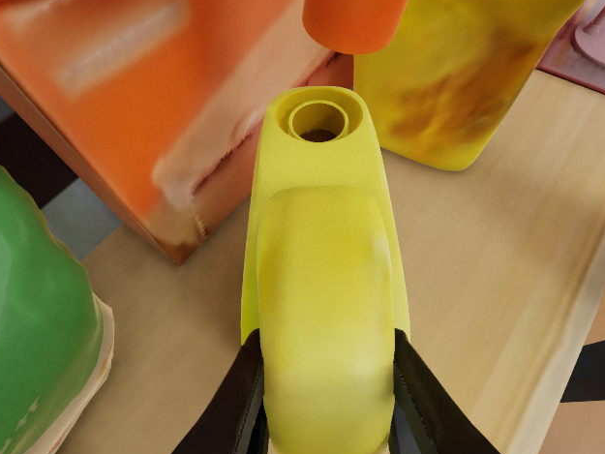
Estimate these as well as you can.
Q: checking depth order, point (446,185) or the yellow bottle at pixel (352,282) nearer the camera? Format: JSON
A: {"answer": "yellow bottle at pixel (352,282)"}
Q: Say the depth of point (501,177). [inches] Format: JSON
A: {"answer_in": 14.7}
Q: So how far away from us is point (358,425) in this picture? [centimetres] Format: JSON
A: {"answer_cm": 8.1}
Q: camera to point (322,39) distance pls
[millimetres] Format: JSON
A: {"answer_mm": 119}
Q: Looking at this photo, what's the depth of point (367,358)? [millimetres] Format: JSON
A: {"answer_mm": 80}
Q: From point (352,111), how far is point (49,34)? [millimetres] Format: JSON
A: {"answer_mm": 131}
